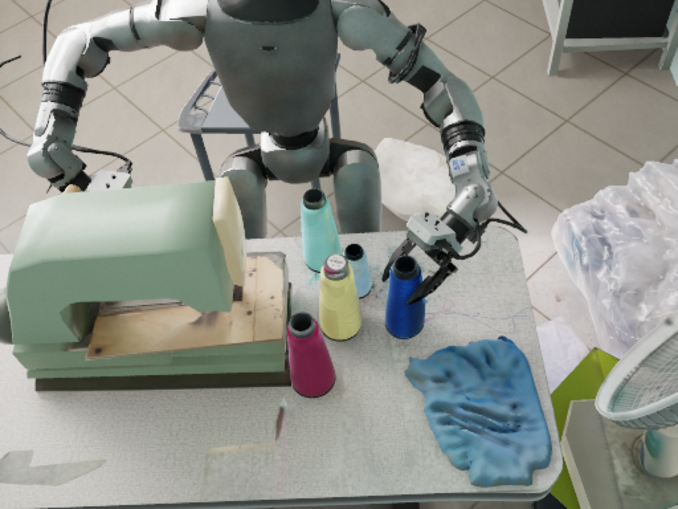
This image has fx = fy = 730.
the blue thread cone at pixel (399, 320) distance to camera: 112.1cm.
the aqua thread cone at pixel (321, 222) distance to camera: 118.5cm.
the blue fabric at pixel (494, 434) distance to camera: 107.1cm.
